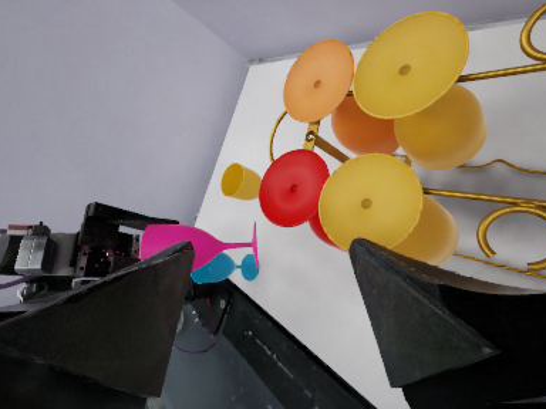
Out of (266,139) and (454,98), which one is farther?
(266,139)

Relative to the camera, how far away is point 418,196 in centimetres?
16.4

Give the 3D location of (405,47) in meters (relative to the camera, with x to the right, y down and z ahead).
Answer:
(0.096, -0.114, 0.187)

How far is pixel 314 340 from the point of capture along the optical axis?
21.65 inches

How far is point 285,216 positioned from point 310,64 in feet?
0.485

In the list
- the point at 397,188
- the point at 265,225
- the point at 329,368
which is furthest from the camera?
the point at 265,225

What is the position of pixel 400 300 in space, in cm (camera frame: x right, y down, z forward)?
(4.6, 3.5, 9.4)

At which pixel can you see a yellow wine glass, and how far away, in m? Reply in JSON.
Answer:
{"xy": [435, 112], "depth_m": 0.226}

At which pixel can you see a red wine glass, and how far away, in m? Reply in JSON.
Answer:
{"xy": [290, 179], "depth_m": 0.241}

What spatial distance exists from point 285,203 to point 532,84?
0.464m

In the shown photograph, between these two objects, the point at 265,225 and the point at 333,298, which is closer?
the point at 333,298

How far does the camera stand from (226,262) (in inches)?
24.29

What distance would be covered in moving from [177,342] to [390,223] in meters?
0.949

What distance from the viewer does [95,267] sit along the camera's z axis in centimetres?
37.3

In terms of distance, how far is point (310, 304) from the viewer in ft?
1.883

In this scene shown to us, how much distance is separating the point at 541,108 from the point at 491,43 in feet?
0.495

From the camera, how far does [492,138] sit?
0.421 metres

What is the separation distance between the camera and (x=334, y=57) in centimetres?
22.8

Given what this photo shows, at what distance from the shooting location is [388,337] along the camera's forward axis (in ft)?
0.349
